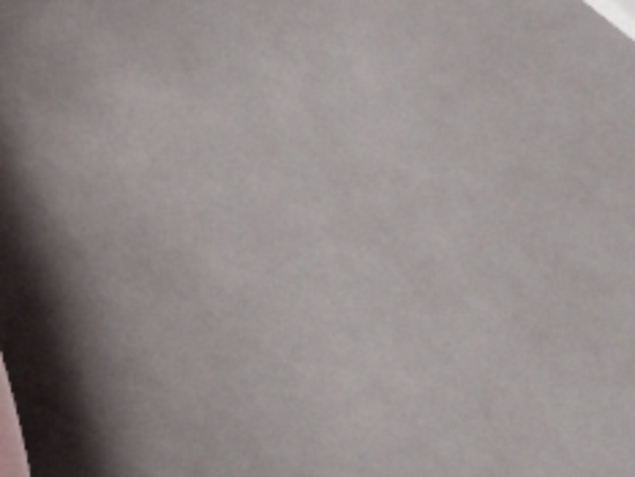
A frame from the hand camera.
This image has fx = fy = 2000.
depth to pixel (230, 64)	208 mm
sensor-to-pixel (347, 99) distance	202 mm
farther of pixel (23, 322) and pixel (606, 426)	pixel (23, 322)
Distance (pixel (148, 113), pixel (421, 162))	32 mm
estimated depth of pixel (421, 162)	199 mm
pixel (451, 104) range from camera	197 mm
